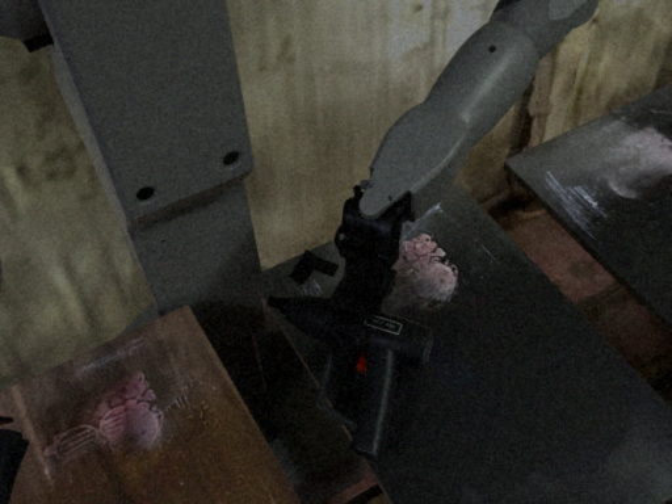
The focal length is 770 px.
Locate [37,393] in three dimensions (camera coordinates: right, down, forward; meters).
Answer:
(-0.445, 0.210, 1.144)

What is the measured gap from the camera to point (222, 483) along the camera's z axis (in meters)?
1.047

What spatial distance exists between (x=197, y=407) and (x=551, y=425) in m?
0.508

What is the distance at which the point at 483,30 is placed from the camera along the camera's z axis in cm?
102.0

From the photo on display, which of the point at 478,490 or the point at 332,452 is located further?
the point at 332,452

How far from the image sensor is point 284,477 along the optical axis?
105.0cm

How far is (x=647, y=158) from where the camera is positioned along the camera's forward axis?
1400 millimetres

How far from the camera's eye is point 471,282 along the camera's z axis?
1238mm

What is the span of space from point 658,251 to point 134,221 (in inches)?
33.00

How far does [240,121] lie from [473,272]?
48.7 cm

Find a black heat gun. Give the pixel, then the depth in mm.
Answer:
[377, 357], 1065 mm

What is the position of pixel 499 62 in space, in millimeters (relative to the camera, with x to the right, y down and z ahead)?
(211, -245, 990)

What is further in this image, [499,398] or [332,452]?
[332,452]

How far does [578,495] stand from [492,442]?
0.419 ft

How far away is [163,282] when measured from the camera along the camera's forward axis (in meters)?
1.200

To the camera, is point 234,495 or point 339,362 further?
point 339,362

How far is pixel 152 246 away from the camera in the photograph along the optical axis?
1.132 metres

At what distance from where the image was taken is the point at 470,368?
3.740 feet
